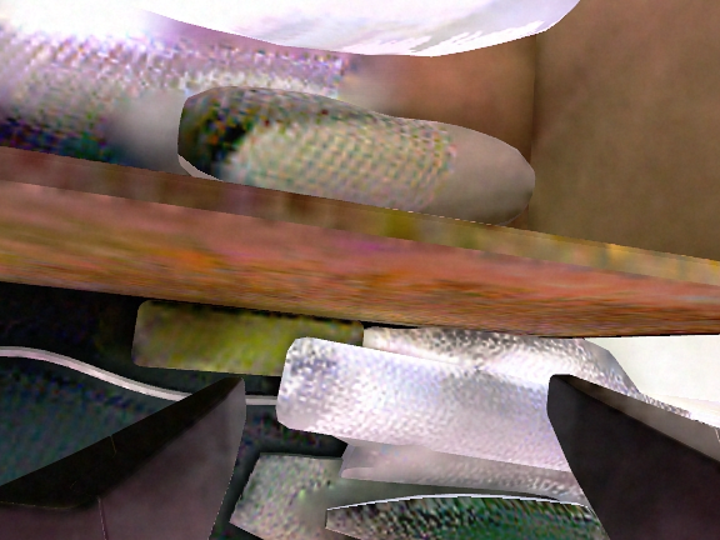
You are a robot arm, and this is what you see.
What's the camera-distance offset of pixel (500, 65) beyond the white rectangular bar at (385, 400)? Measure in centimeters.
4

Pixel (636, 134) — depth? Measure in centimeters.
12

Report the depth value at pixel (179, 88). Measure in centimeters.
15

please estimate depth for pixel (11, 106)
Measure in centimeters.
14

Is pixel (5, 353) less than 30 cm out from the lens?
Yes.

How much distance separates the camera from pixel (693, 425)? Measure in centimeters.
7

